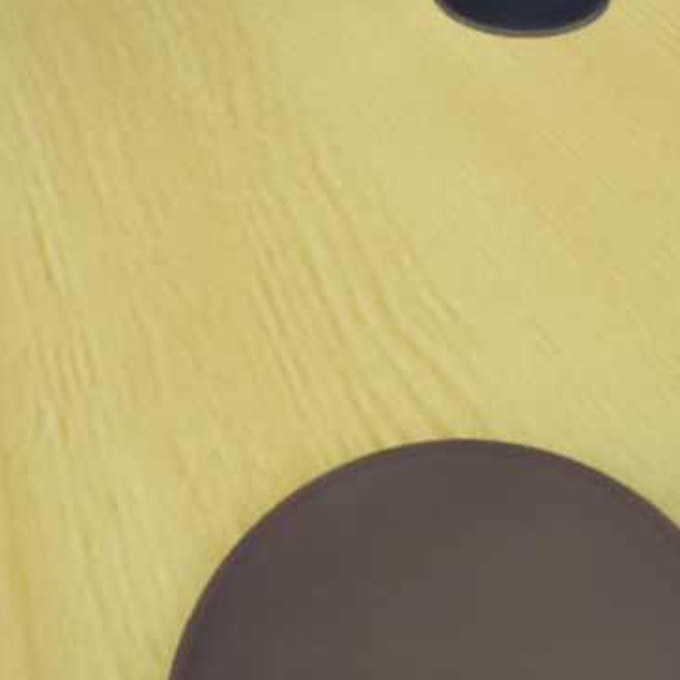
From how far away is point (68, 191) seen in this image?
0.254 meters

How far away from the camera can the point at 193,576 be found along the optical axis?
0.585 feet

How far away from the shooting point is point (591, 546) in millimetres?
171

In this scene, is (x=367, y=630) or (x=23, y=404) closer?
(x=367, y=630)

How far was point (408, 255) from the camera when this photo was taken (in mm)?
230

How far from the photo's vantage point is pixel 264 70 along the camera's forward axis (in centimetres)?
28.6

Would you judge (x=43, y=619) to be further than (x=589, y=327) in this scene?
No

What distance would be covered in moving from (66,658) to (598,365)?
119 millimetres

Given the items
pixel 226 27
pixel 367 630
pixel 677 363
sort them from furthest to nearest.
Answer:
pixel 226 27, pixel 677 363, pixel 367 630

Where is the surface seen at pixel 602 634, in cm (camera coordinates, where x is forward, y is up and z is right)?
(16.0, -5.1, 4.5)

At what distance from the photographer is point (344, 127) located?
265mm

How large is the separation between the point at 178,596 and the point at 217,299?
0.074 metres

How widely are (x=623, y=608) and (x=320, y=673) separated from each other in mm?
54

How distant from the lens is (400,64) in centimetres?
28.4

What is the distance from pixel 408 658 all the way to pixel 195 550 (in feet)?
0.152

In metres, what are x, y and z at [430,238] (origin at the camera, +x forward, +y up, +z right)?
(0.233, 0.025, 0.023)

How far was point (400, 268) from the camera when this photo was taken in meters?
0.227

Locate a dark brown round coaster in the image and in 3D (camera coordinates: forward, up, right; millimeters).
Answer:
(499,671), at (157, -56, 27)
